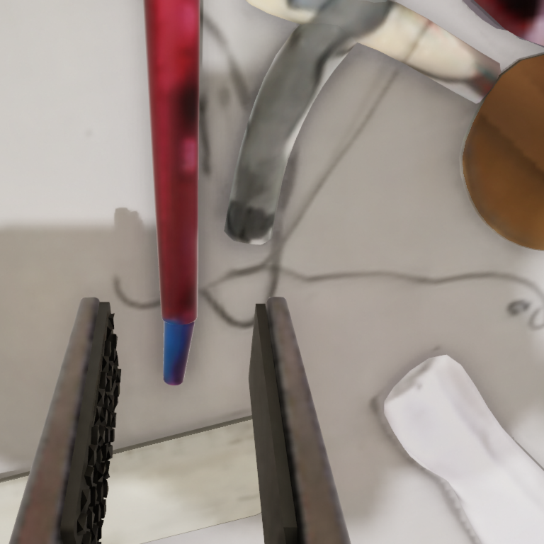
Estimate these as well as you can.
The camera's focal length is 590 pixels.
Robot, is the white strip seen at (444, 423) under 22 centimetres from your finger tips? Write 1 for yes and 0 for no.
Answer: 1
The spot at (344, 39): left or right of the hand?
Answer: right
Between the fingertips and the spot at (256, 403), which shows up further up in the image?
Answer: the fingertips
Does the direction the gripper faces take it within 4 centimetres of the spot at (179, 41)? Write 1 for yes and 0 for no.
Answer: 0
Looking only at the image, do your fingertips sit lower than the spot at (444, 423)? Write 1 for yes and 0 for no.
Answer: 0
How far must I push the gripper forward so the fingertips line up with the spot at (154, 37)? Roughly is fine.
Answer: 5 centimetres
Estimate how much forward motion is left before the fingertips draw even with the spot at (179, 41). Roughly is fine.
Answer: 4 centimetres
